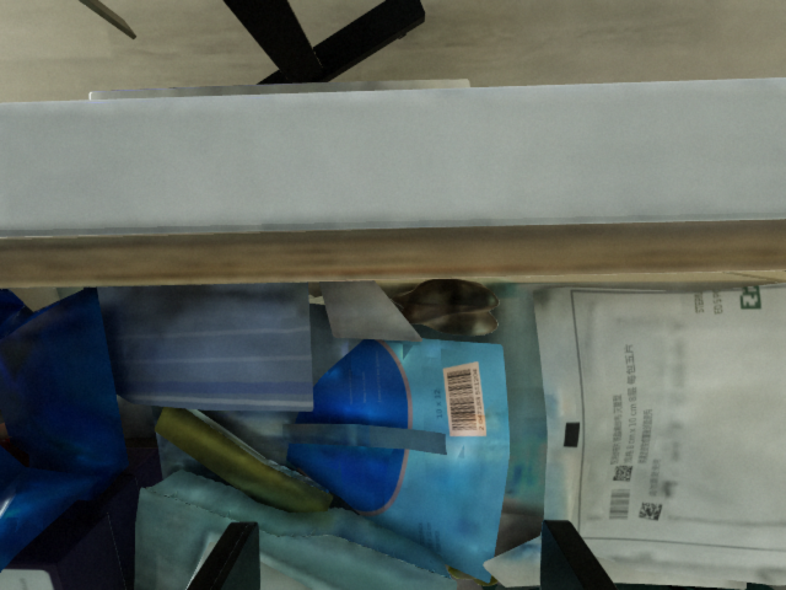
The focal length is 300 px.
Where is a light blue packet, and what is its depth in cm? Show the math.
Position in the image: (428, 412)
Edges: (282, 433), (508, 465)
Size in pixels = sqrt((508 - 282)**2 + (465 - 433)**2) = 228 px
True size ~ 10.0 cm
Distance = focal length * true size / size in pixels = 300 * 10.0 / 228 = 13.2 cm
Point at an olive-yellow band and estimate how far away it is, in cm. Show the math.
Position in the image: (217, 441)
Edges: (160, 415), (317, 511)
Size in pixels = sqrt((317 - 160)**2 + (511 - 415)**2) = 184 px
True size ~ 9.1 cm
Distance = focal length * true size / size in pixels = 300 * 9.1 / 184 = 14.8 cm
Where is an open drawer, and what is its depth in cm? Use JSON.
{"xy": [709, 205], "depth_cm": 4.6}
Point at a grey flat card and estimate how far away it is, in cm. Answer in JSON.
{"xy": [350, 305], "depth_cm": 12.3}
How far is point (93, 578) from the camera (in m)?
0.134
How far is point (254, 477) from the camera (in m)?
0.149
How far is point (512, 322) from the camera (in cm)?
14.3
